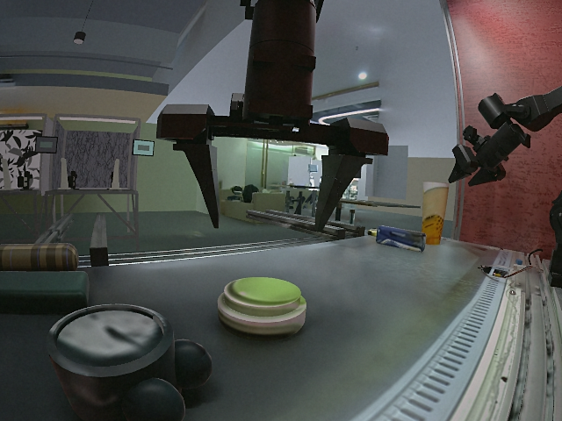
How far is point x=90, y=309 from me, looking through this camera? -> Depth: 128 mm.
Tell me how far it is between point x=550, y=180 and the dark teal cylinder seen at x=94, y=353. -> My estimate is 932 mm.
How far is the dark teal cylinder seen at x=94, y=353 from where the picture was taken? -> Depth: 93 mm.
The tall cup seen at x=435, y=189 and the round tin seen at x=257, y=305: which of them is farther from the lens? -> The tall cup is the farther one.
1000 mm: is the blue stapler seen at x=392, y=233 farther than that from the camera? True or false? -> false
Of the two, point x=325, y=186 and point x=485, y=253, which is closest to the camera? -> Point x=325, y=186 is closest.
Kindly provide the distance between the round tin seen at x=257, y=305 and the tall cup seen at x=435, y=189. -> 593 mm or so.
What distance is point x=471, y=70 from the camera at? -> Approximately 614 mm.
